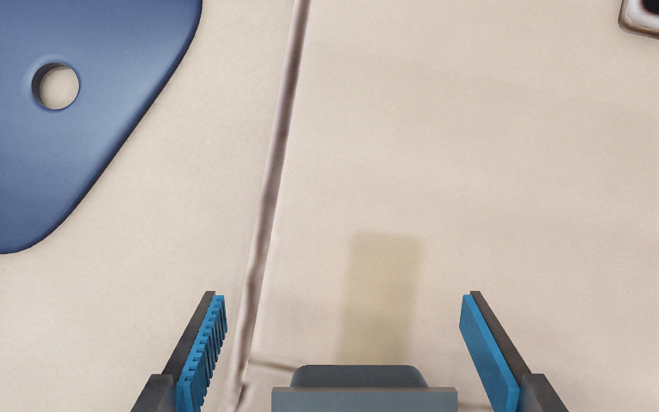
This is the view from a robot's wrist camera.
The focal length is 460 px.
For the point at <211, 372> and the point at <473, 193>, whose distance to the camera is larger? The point at <473, 193>
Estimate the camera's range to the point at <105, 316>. 295 millimetres
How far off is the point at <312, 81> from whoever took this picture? 295 millimetres
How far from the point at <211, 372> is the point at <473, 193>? 200 millimetres
